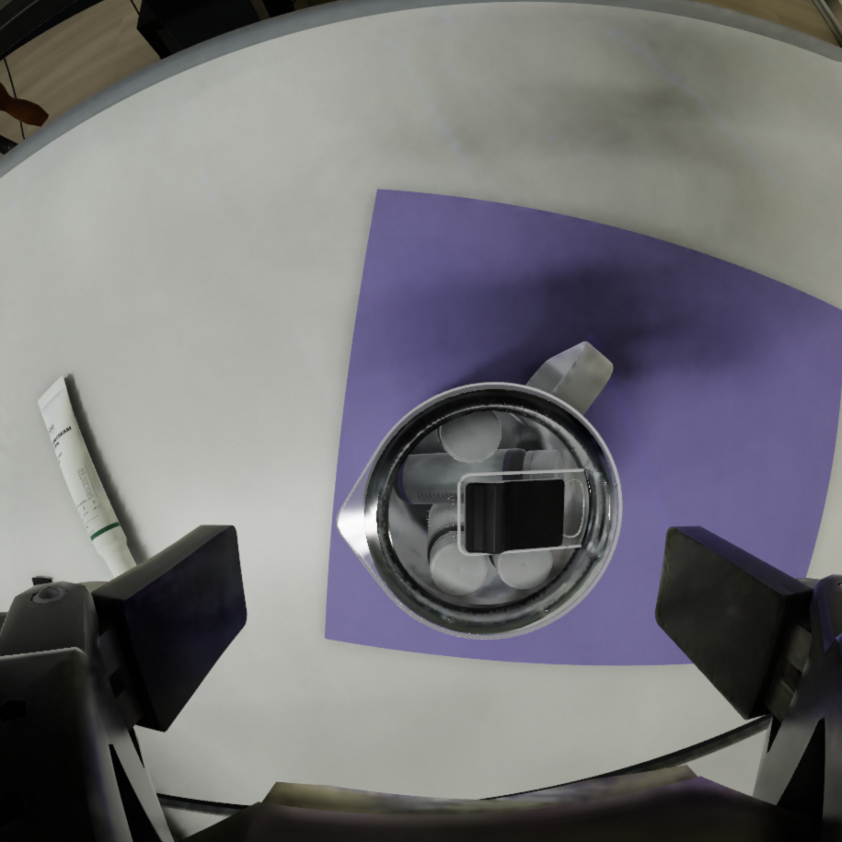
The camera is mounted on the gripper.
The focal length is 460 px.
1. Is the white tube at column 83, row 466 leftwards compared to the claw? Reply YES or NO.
YES.
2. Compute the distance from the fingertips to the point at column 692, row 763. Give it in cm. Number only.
35.5
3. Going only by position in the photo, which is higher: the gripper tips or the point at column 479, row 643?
The gripper tips.
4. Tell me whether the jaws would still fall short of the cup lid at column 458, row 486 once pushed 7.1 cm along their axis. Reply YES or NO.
NO.
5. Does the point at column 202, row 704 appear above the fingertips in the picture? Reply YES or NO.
NO.
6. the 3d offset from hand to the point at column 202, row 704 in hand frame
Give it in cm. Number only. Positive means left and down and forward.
[17.0, 17.9, 15.0]
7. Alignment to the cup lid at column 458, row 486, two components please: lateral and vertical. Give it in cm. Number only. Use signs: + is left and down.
[-0.4, -0.6]
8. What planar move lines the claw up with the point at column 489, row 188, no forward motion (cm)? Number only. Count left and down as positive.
[-2.7, -15.2]
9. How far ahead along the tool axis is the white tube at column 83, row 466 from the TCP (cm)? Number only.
13.5
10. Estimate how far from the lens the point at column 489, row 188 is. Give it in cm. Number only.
22.8
